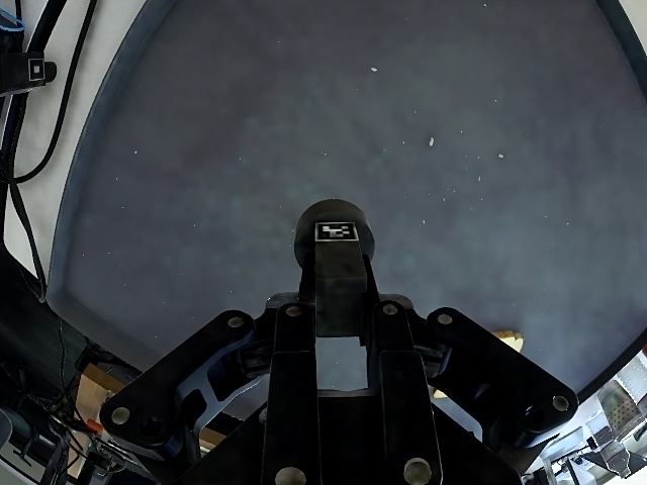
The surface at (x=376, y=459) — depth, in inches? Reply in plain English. About 2.3 in.
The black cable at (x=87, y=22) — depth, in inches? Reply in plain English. About 6.1 in.
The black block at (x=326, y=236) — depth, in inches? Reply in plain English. About 5.5 in.
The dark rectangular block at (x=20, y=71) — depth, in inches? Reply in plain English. About 5.3 in.
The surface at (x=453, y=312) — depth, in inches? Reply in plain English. About 3.9 in.
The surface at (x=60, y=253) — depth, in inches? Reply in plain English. About 9.6 in.
